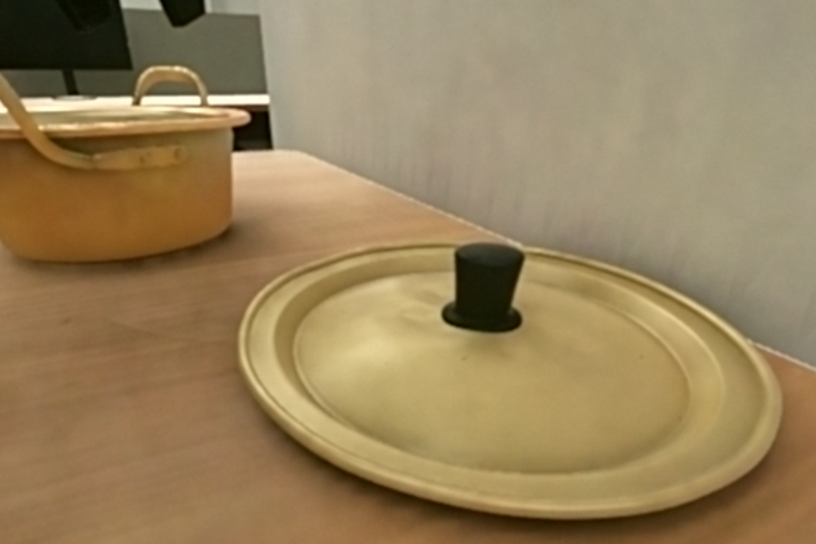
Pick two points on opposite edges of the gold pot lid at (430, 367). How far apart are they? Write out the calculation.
True span ≈ 15.2 cm
Edge pixels: (237, 340), (779, 418)
Span in the image = √((779 - 237)² + (418 - 340)²) = 548 px
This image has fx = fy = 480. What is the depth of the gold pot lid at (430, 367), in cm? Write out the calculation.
Distance from the camera = focal length × true span / span in the image = 480 × 15.2 / 548 = 13.3 cm
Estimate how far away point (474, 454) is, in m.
0.120
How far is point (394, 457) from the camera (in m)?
0.112
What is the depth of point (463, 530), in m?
0.103
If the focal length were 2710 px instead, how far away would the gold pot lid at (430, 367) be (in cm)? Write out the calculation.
Distance from the camera = focal length × true span / span in the image = 2710 × 15.2 / 548 = 75.2 cm
